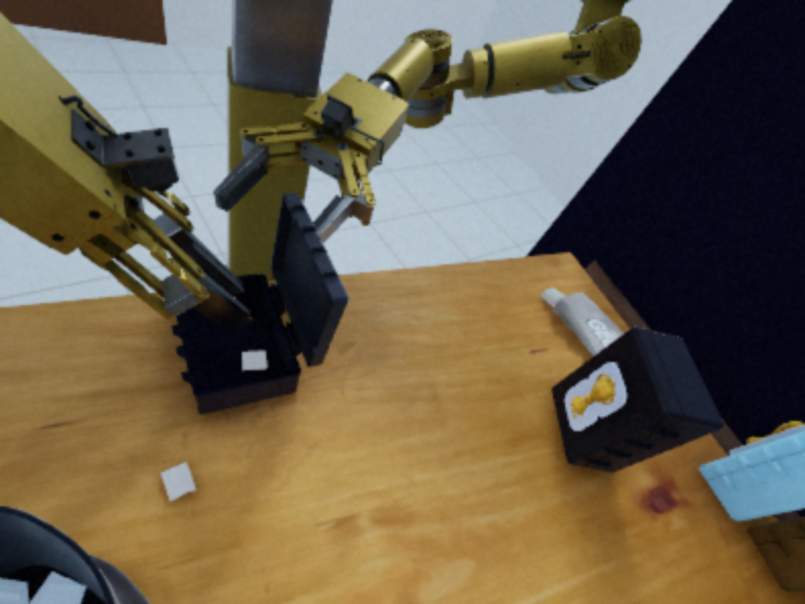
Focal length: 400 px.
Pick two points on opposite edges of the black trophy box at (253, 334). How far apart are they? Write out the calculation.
Real span ≈ 15.8 cm
Edge pixels: (195, 402), (327, 250)
Span in the image = √((327 − 195)² + (402 − 250)²) = 201 px
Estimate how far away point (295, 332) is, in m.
0.361
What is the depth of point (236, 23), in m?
0.602
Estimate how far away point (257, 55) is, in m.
0.635
